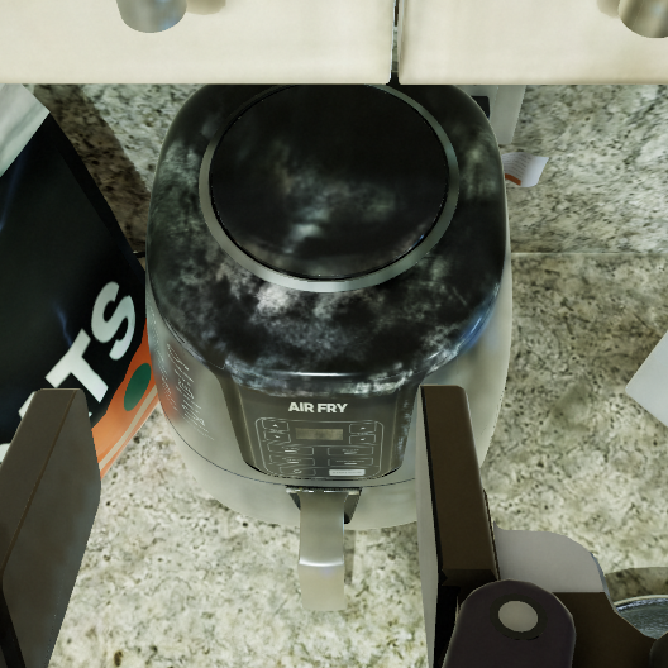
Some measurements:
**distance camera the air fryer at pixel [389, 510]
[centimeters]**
66.1 cm

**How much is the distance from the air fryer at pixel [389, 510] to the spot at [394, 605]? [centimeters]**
11.5 cm

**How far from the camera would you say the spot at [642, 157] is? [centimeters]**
72.9 cm

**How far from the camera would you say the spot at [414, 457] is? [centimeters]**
56.7 cm

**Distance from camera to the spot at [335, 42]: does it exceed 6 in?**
Yep

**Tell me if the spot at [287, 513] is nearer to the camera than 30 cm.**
Nope

